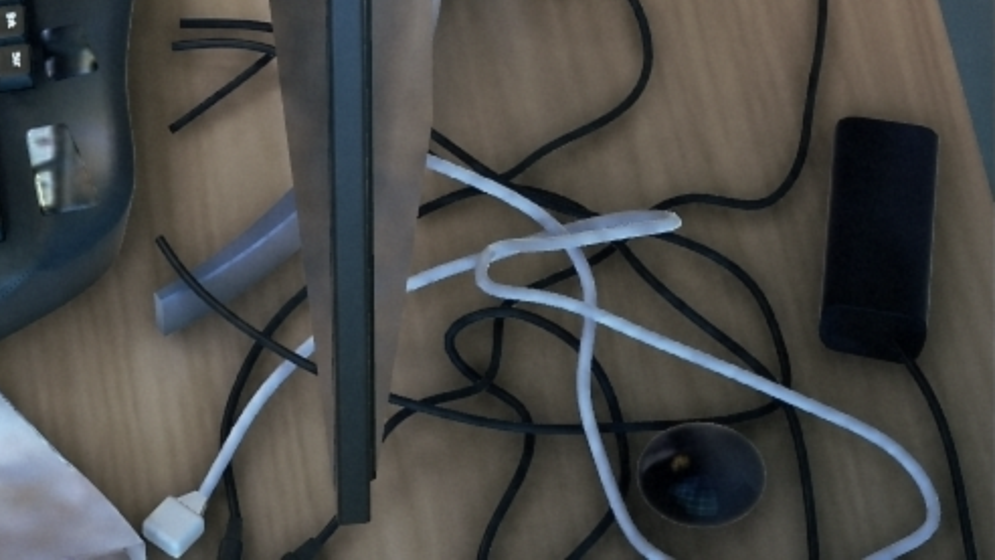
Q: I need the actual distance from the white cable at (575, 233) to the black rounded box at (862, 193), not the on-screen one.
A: 0.11 m
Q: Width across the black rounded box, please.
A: 0.04 m
